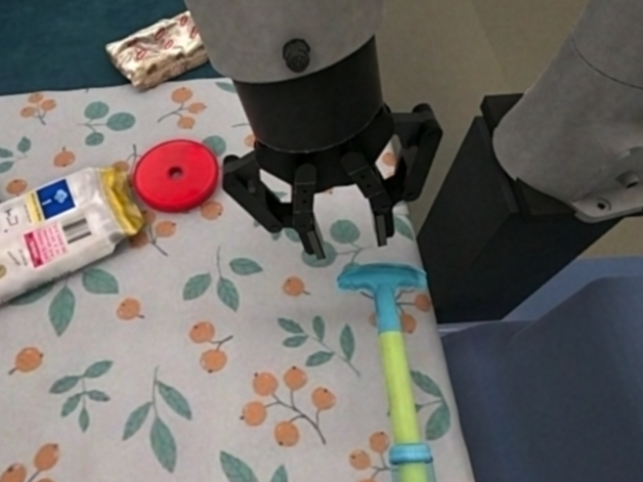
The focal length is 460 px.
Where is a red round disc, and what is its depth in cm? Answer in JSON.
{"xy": [164, 160], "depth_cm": 52.9}
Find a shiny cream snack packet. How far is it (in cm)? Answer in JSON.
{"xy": [155, 57], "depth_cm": 59.1}
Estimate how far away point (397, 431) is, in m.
0.33
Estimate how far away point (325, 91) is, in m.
0.21
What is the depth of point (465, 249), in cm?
61.9
